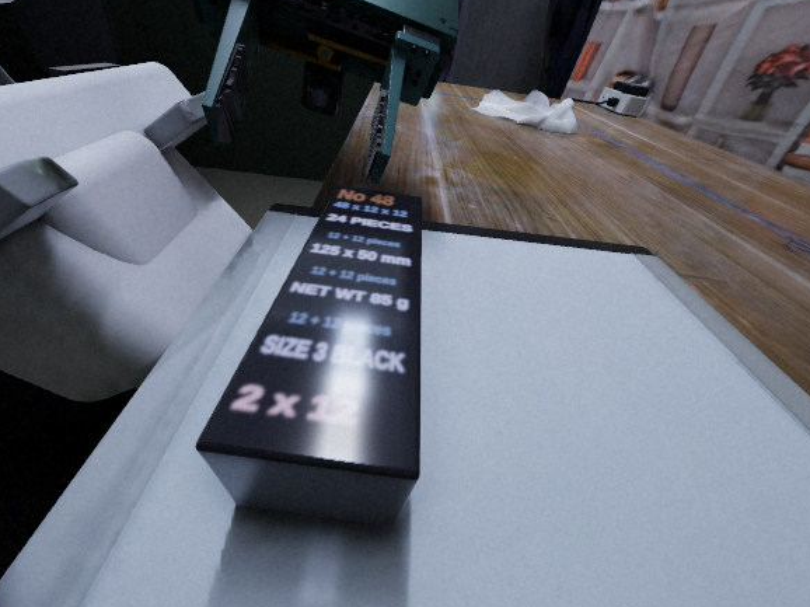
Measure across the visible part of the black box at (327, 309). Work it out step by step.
True span ~ 12.7 cm
Opposite edges: (300, 512), (344, 185)
Span in the image = sqrt((344 - 300)**2 + (512 - 185)**2) = 330 px
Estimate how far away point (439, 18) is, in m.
0.180
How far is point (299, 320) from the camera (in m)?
0.086
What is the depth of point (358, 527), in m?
0.084
